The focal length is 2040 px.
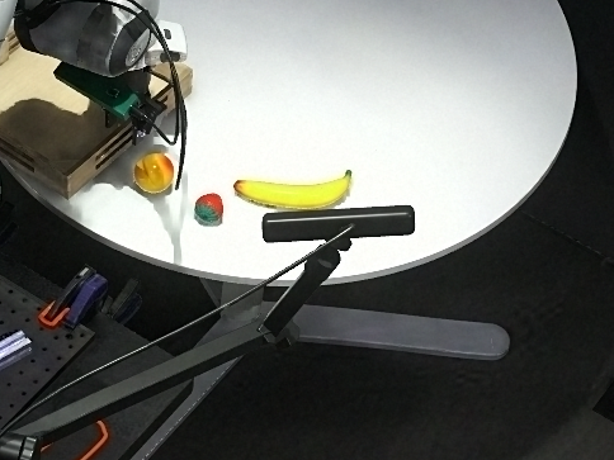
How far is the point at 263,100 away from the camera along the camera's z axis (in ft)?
10.691

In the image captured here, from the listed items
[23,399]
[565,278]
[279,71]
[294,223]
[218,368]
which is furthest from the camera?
[565,278]

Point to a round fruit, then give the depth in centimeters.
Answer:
(147, 175), 307.1 centimeters

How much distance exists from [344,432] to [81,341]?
1042 millimetres

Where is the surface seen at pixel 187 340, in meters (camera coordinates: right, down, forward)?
(-0.227, 0.209, 3.863)

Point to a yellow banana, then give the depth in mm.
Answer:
(282, 197), 3087 mm

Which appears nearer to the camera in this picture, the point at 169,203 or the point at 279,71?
the point at 169,203

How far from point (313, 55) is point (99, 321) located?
0.705m

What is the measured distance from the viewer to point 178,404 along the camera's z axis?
279.3 centimetres

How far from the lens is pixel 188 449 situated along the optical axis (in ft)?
12.146

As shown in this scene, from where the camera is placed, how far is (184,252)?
3.041 meters

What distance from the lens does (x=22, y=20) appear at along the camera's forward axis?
2.854 meters

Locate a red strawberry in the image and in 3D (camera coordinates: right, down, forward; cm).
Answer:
(203, 207), at (-15.5, -3.4, 305.2)

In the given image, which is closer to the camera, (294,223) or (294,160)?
(294,223)

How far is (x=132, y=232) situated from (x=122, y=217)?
34mm

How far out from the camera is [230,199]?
3.117 metres

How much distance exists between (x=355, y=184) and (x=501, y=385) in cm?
83.9

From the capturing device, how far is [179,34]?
3.010 metres

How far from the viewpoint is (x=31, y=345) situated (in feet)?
9.103

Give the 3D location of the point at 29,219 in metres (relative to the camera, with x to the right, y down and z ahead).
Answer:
(-0.547, -0.020, 4.024)
